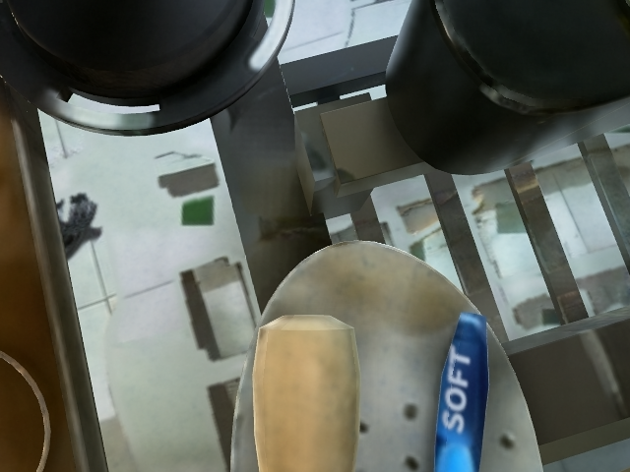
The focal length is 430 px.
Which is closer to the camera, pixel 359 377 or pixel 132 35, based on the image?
pixel 359 377

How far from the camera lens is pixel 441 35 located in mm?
87

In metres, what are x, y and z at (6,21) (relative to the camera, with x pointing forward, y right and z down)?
(0.124, -0.091, -0.063)

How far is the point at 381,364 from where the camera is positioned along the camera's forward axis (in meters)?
0.110

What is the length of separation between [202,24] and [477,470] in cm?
13.2

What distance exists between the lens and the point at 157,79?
120 millimetres

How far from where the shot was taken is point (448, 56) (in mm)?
88

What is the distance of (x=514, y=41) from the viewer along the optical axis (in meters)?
0.086

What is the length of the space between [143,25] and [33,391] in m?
0.103

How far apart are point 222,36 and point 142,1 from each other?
0.024 meters

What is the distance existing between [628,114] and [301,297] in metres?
0.097

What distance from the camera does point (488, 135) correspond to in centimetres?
9.8

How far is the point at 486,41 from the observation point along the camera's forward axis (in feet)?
0.279

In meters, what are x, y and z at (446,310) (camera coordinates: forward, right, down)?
(0.112, 0.034, 0.019)

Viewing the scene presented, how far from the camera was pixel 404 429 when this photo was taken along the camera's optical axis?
0.356 feet

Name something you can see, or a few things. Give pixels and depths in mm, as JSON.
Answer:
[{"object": "rubber band", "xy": [42, 459], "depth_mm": 109}, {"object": "blue toothbrush", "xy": [467, 386], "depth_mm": 100}, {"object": "wooden handled awl", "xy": [309, 439], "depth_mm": 77}]
